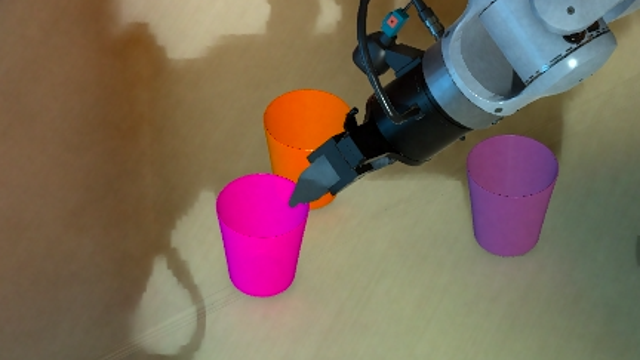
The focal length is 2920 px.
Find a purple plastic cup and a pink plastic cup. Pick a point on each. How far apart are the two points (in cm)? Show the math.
Purple plastic cup: at (504, 171), depth ≈ 246.2 cm
Pink plastic cup: at (271, 225), depth ≈ 243.9 cm
Gap across the image ≈ 20.2 cm
Depth gap = 246.2 − 243.9 = 2.3 cm
Total distance = √(gap across the image² + depth gap²) = √(20.2² + 2.3²) = 20.3 cm
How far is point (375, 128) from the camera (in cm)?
224.1
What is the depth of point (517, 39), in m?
2.15
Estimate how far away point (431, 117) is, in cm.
221.8
